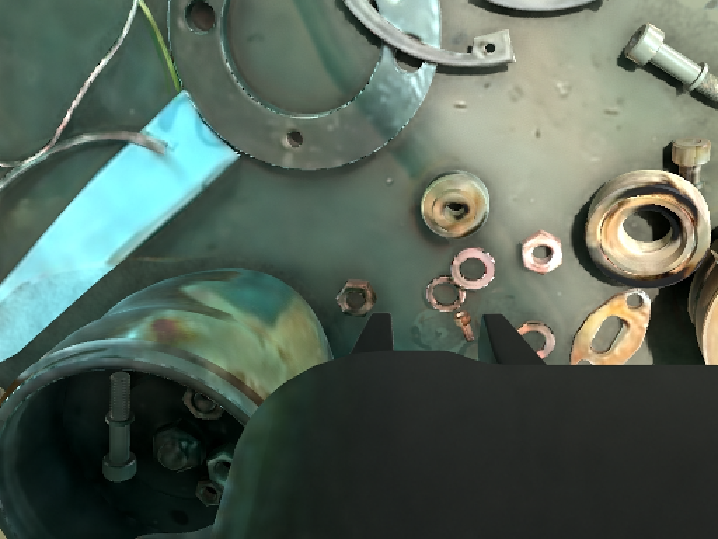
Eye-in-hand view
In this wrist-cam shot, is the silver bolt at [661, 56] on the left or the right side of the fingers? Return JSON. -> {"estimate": "right"}
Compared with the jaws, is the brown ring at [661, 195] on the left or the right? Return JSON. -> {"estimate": "right"}
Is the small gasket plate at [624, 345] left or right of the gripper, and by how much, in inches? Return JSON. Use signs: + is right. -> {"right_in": 2.7}
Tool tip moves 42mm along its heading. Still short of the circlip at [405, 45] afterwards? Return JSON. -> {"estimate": true}
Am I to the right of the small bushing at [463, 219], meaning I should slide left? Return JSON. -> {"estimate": false}
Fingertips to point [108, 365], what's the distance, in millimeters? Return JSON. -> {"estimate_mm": 88}
